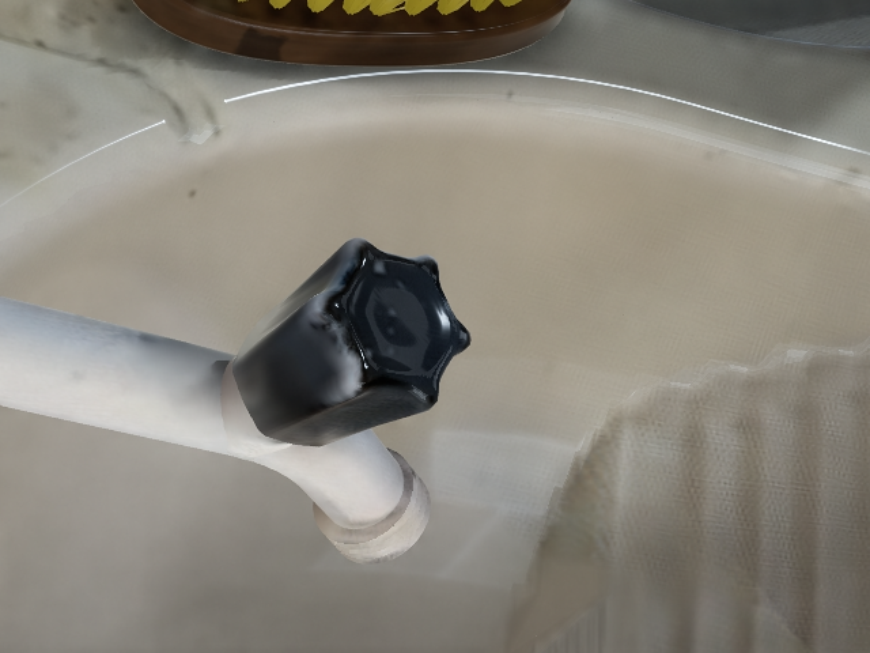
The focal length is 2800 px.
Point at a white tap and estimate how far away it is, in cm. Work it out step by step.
Pixel: (352, 332)
Edge pixels: (240, 394), (445, 298)
Apparent span = √((445 − 240)² + (394 − 298)²) = 226 px
Real span ≈ 3.8 cm
Depth = focal length × real span / apparent span = 2800 × 3.8 / 226 = 47.1 cm
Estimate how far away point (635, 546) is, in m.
0.791
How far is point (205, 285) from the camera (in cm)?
74.8
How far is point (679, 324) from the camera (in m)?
0.802
